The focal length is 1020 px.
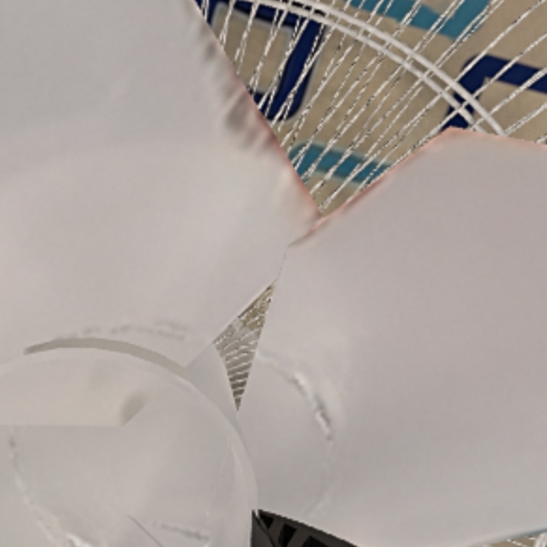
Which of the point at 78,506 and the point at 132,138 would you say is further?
the point at 78,506

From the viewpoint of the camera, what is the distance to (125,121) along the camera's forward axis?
195 mm

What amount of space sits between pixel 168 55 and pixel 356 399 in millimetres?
81

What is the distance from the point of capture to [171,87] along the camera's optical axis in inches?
7.75

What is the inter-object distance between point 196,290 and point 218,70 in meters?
0.04

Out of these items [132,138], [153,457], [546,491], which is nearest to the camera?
[132,138]

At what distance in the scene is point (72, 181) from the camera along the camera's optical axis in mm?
194

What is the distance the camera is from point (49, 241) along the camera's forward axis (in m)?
0.19

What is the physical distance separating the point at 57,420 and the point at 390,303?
7.1cm

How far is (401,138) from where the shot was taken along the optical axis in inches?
15.44

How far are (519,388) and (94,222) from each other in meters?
0.10

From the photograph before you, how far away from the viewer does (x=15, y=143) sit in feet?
0.63

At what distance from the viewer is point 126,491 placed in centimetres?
22.0

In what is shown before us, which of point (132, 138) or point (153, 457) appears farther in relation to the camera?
point (153, 457)

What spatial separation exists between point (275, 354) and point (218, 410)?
0.062ft

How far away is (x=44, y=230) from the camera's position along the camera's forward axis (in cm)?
19.4

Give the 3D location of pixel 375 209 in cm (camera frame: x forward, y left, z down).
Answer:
(20.1, -1.9, -1.2)

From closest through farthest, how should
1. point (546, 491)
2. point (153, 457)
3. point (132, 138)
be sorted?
1. point (132, 138)
2. point (153, 457)
3. point (546, 491)

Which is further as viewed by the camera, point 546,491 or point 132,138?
point 546,491

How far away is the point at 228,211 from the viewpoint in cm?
20.1

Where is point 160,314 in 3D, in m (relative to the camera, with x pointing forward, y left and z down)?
(0.200, 0.022, 0.008)

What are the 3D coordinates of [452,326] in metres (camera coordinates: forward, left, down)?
(0.216, -0.036, 0.011)
